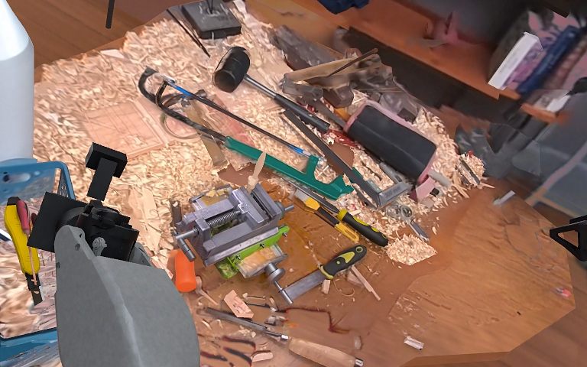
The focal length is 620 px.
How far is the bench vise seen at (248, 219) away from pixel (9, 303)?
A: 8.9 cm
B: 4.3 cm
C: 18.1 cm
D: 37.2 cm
D
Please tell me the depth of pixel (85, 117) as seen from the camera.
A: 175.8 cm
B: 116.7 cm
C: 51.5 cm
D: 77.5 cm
B
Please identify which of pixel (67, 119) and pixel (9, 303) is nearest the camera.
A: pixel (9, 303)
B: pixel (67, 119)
A
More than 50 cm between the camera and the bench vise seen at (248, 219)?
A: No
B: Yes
B
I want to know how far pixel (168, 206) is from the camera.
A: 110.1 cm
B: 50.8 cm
A
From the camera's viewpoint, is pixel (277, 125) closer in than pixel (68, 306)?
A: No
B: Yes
A
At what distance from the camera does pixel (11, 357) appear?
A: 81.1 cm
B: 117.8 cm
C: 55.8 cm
A
